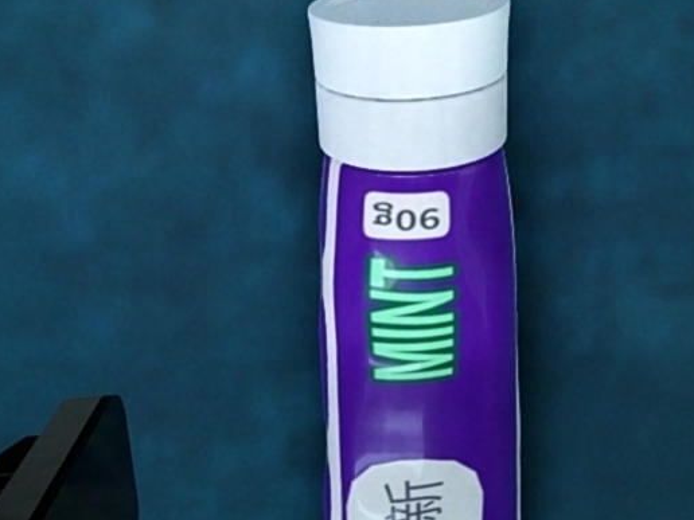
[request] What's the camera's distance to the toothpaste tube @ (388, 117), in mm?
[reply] 176mm
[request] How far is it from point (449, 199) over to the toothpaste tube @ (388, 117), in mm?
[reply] 18mm
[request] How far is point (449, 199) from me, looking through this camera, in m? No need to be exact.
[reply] 0.18m
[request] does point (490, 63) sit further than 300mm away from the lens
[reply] No
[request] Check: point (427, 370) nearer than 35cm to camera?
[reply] Yes
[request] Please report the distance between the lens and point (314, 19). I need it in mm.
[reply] 178mm
